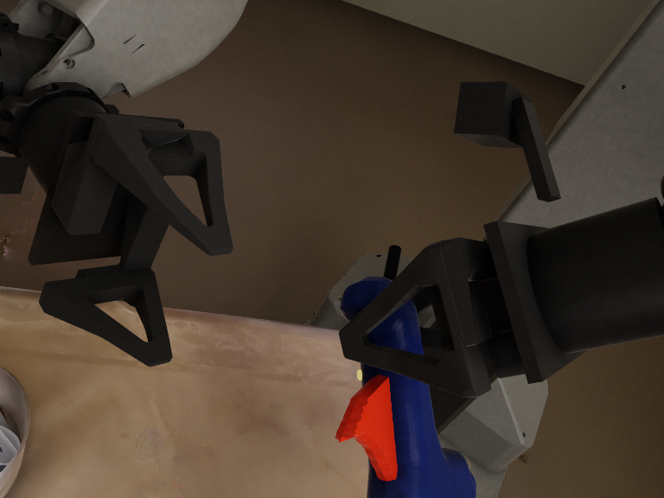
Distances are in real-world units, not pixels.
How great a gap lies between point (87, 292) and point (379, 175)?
76.99 inches

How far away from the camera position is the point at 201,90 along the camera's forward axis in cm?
217.7

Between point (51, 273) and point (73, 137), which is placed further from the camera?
point (51, 273)

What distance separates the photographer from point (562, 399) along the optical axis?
5.926 feet

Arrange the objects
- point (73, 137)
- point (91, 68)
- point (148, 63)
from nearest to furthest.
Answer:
1. point (73, 137)
2. point (91, 68)
3. point (148, 63)

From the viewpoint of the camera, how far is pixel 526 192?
0.723 m

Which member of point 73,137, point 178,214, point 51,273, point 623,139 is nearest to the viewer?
point 178,214

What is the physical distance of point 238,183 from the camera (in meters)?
1.902

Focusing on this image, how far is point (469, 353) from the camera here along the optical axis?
26.1cm

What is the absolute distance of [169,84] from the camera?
212.3cm

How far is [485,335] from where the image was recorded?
263 millimetres

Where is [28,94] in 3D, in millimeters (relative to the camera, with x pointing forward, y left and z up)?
(359, 178, 90)

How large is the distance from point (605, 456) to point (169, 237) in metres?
1.352

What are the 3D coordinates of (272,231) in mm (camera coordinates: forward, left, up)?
(1815, 176, 53)

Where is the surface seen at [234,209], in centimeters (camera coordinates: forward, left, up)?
(181.4, 28.8, 11.7)

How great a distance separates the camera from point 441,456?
32.6 centimetres

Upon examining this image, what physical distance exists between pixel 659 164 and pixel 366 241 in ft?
4.385

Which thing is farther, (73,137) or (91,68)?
(91,68)

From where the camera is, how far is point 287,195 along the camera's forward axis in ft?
6.420

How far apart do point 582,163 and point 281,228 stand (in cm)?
123.8

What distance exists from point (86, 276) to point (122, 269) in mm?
24

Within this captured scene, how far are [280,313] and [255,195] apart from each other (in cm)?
45.2
